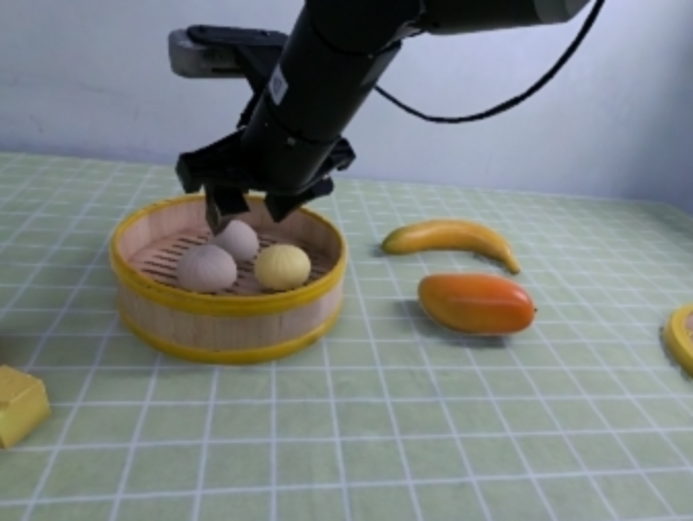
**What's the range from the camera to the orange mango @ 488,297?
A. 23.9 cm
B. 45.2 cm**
B

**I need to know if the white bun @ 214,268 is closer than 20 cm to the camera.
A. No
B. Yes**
A

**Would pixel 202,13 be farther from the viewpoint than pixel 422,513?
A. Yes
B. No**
A

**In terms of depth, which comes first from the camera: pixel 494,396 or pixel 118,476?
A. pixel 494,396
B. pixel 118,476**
B

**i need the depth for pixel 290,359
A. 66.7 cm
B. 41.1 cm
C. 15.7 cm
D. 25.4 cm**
B

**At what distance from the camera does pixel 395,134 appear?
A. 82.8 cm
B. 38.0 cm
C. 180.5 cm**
A

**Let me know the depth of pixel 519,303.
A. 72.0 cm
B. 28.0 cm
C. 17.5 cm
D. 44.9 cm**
D

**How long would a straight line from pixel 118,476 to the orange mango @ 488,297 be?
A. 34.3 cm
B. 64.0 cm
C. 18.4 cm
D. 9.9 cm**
A

